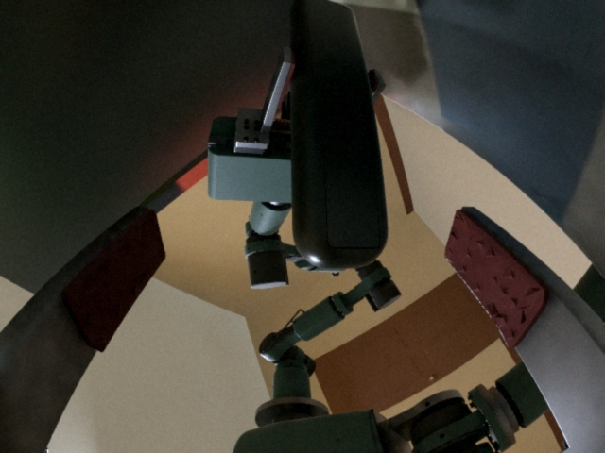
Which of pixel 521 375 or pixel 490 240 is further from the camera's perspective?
pixel 521 375

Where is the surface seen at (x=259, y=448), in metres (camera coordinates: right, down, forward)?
(-0.078, 0.406, 0.361)

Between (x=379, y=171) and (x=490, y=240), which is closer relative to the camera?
(x=490, y=240)

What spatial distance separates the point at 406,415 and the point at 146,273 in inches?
16.94

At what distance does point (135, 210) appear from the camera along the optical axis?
2.58 inches

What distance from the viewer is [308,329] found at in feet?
1.918

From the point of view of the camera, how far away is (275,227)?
1.132 ft

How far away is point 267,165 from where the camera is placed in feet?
0.693

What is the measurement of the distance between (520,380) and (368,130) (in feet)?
1.292

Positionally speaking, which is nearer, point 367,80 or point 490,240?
point 490,240

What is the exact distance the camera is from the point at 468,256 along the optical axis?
62mm

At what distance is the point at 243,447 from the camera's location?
1.240ft

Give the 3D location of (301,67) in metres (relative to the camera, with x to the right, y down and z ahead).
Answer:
(-0.001, -0.094, 0.137)

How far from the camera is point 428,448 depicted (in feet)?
0.801

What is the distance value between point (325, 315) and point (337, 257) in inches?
19.31

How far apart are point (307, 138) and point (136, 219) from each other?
0.297ft

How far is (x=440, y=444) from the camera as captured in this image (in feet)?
0.779
